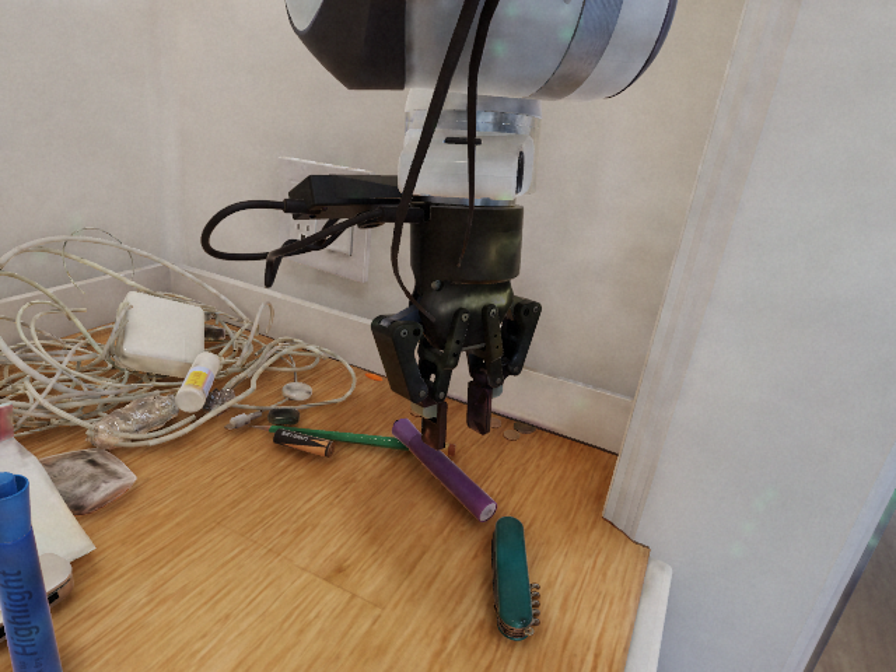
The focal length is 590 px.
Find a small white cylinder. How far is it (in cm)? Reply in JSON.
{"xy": [199, 392], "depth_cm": 49.1}
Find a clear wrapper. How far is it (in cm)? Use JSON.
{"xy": [136, 419], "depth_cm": 46.7}
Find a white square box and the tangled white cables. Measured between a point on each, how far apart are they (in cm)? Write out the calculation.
White square box: pixel (151, 347), depth ~ 53.1 cm
Tangled white cables: pixel (24, 359), depth ~ 51.2 cm
Offset across the image ~ 10.2 cm
Depth offset = 53.1 - 51.2 = 1.9 cm
Distance = sqrt(offset across the image**2 + depth offset**2) = sqrt(10.2**2 + 1.9**2) = 10.4 cm
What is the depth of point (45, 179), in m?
0.57
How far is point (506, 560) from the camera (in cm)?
38.0
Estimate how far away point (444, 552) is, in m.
0.40
